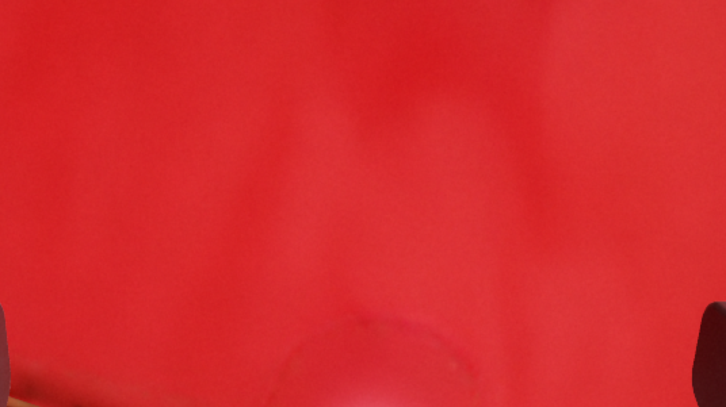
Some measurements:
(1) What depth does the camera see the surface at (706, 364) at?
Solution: 11.2 cm
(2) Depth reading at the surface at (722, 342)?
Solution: 10.8 cm
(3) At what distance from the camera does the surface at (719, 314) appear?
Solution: 10.9 cm
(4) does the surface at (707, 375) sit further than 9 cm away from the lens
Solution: yep
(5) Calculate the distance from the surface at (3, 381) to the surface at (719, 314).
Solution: 7.2 cm
